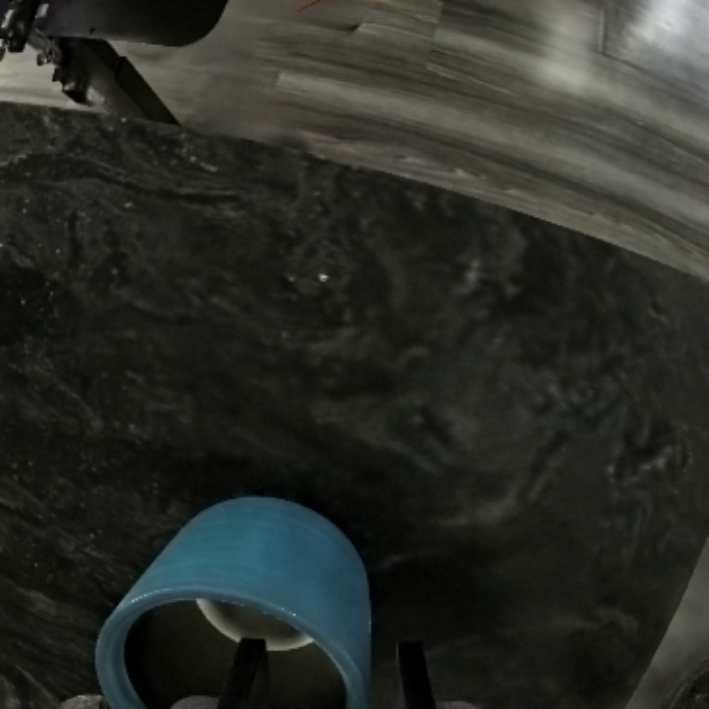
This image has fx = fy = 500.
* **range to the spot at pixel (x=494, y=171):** 104.2 cm
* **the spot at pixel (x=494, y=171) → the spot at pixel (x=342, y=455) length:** 100.6 cm
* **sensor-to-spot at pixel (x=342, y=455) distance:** 20.0 cm
